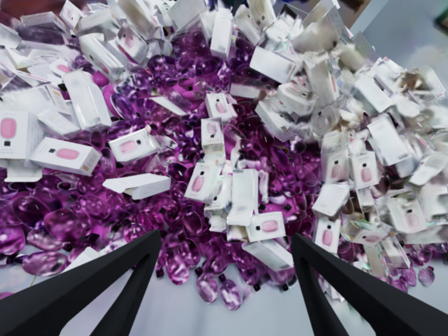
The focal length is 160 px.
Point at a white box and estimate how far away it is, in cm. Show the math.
Pixel: (16, 129)
Endpoints: (13, 181), (16, 110)
Apparent size = sqrt((16 - 13)^2 + (181 - 110)^2) = 71 px
Actual size: about 11.8 cm
Depth = focal length * actual size / apparent size = 160 * 11.8 / 71 = 26.6 cm
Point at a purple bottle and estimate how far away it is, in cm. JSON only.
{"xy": [5, 239], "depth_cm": 27.2}
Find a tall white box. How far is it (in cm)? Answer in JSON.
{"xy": [91, 115], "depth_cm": 32.1}
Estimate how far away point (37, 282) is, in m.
0.283
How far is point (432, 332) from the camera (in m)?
0.039
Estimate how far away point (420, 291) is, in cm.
50.8
